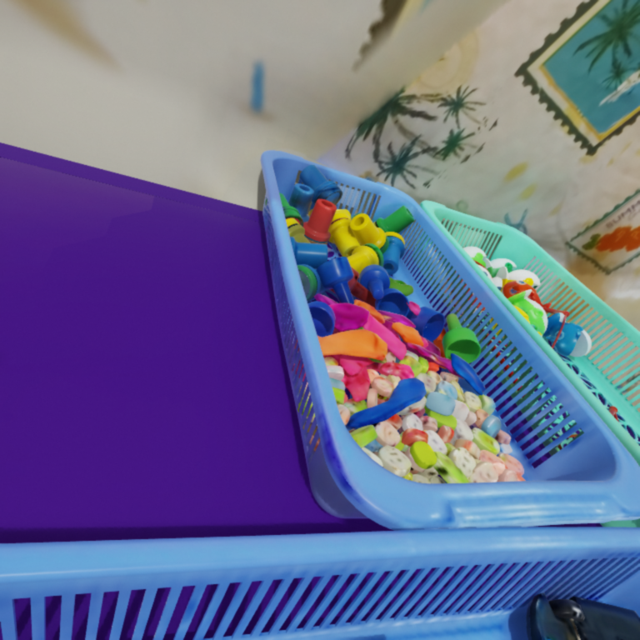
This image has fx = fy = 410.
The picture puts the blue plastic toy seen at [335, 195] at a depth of 302 mm.
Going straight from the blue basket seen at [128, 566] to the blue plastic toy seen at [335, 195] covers 269 mm.
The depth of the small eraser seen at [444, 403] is 195 mm.
